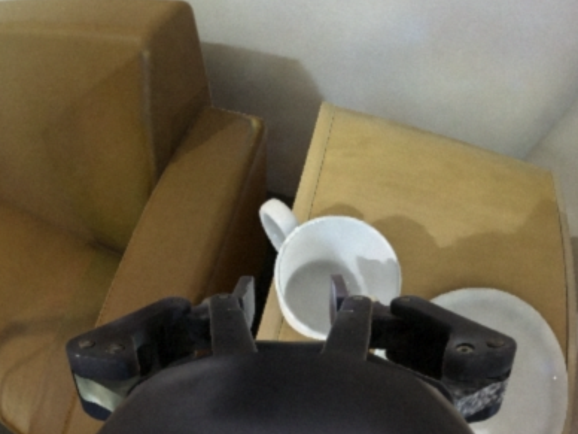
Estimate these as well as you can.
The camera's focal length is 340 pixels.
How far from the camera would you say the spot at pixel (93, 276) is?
58.3 cm
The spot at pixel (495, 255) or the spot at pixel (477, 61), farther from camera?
the spot at pixel (477, 61)
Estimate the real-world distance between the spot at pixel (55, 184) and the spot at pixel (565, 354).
80.8 cm
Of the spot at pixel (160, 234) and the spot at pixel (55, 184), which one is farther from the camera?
the spot at pixel (55, 184)
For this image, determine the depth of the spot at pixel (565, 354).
29.5 cm
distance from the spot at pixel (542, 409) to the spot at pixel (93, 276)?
74.7 cm
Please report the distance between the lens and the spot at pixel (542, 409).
26.3 cm
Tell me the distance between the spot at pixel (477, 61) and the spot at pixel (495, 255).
35.2 cm
